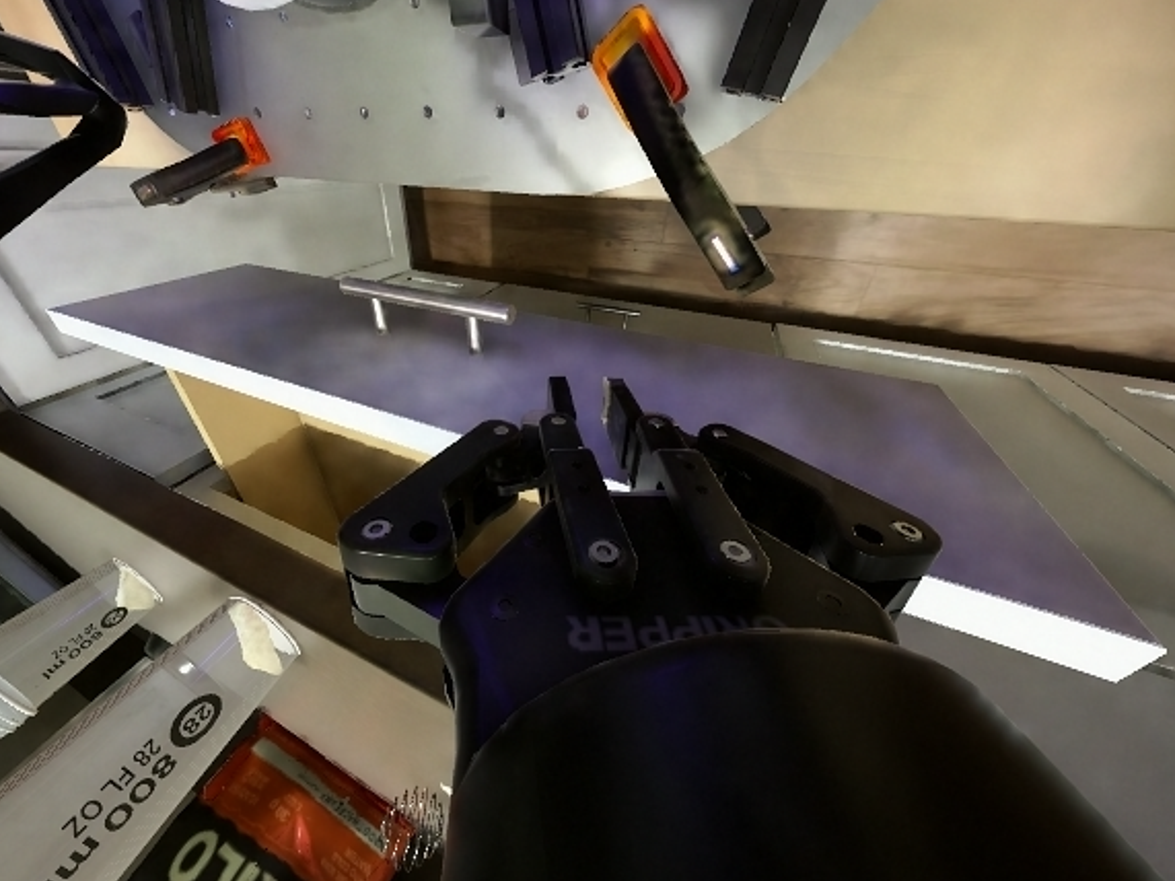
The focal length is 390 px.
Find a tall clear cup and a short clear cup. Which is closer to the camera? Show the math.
Tall clear cup: at (227, 659), depth ≈ 26.4 cm
Short clear cup: at (17, 651), depth ≈ 35.8 cm
Comparison: 26.4 < 35.8
Closer: tall clear cup
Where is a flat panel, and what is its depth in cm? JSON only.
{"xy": [1153, 414], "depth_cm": 53.5}
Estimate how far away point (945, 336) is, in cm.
80.0
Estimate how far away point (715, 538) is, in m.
0.077
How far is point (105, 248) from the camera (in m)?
0.533
